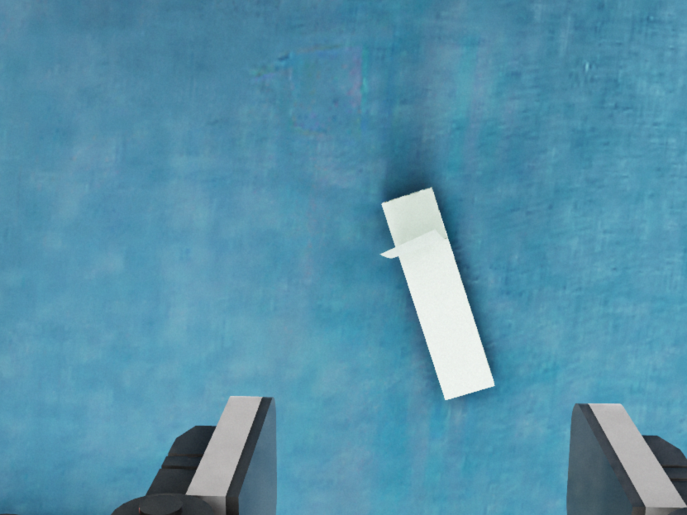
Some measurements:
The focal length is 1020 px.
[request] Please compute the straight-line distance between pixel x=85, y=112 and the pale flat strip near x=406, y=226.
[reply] 130 mm
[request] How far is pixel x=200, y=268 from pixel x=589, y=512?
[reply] 260 mm
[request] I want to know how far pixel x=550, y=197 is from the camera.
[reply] 371 mm
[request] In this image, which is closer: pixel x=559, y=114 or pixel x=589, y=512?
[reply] pixel x=589, y=512
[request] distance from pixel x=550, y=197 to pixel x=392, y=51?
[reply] 78 mm
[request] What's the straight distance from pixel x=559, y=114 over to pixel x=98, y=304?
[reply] 188 mm
